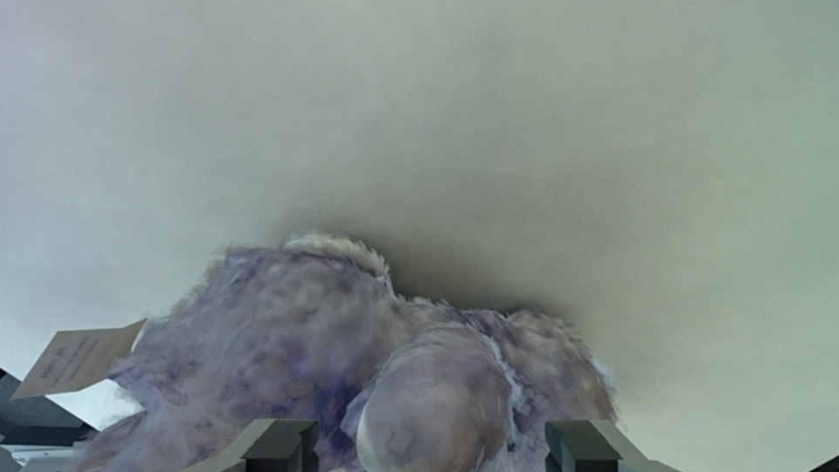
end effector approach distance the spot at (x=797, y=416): 236 millimeters
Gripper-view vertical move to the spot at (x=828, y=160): Up
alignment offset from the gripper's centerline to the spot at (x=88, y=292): Left: 223 millimeters / up: 19 millimeters
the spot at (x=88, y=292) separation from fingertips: 257 millimeters
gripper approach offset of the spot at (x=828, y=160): 66 millimeters
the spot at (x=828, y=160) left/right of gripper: Right
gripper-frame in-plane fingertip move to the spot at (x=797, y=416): Right: 348 millimeters / down: 114 millimeters
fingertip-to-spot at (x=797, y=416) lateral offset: Right: 348 millimeters
